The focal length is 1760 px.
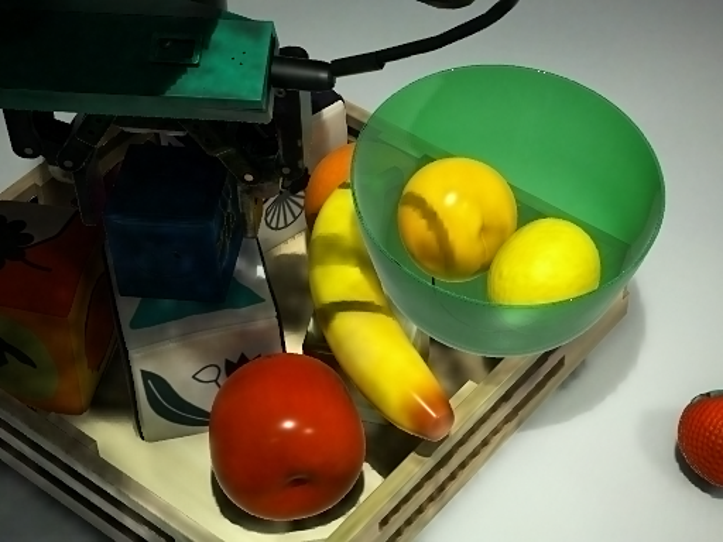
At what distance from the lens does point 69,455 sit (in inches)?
33.18

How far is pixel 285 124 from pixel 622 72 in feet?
1.237

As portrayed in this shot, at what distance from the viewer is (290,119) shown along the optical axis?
2.591 feet

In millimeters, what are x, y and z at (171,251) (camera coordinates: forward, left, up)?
(850, 92, 9)

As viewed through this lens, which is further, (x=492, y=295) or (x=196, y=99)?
(x=492, y=295)

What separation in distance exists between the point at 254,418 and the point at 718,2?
499mm

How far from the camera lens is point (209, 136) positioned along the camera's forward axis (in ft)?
2.621

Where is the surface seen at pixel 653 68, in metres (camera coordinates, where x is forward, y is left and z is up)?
(1.110, -0.184, 0.128)

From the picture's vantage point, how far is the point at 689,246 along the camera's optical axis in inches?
39.36

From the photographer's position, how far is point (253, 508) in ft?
2.768

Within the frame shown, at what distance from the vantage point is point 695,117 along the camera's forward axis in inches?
42.36

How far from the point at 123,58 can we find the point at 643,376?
37.6 cm

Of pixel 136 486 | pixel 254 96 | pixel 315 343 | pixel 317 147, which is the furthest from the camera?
pixel 317 147

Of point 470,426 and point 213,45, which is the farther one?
point 470,426

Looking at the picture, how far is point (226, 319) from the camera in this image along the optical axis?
0.860 metres

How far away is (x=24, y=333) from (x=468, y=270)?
22.4cm

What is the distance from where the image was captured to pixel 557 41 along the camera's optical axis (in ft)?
3.713
